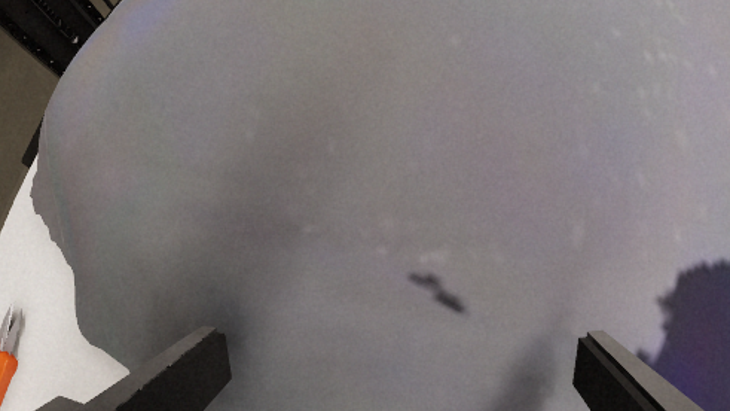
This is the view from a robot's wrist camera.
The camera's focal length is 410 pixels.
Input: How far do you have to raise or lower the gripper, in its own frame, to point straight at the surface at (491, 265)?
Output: up by 0.017 m
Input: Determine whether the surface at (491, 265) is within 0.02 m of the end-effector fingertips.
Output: no
